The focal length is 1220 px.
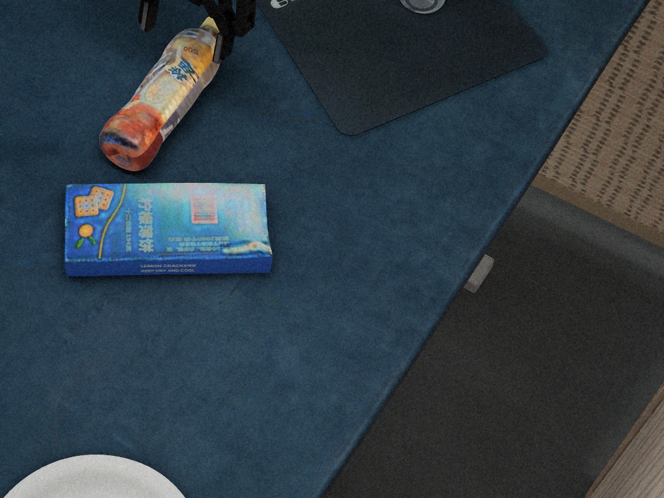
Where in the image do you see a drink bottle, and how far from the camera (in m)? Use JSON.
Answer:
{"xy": [149, 120], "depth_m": 1.348}

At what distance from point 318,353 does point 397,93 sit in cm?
36.6

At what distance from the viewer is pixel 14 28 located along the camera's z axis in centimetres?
147.6

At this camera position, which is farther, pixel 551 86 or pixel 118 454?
pixel 551 86

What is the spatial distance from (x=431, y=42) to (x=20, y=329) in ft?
2.020

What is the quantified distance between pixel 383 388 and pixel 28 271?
1.300ft

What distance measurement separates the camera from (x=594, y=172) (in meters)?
2.187

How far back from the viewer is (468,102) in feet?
4.846

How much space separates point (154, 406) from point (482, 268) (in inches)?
42.61

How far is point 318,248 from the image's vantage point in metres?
1.348

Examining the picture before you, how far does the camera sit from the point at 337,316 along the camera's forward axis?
130.5 centimetres

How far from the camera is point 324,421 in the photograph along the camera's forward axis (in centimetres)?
123.9

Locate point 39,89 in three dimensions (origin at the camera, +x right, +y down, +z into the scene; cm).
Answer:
(-34.2, -18.7, 143.1)

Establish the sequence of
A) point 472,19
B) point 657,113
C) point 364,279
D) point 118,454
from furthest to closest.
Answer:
point 657,113 > point 472,19 > point 364,279 > point 118,454

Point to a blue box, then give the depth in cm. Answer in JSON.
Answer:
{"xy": [102, 240], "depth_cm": 128.7}

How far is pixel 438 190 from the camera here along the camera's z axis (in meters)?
1.403

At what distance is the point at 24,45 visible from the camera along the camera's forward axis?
1.464m

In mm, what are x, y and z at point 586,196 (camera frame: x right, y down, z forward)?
(467, -96, 2244)

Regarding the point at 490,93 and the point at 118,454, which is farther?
the point at 490,93
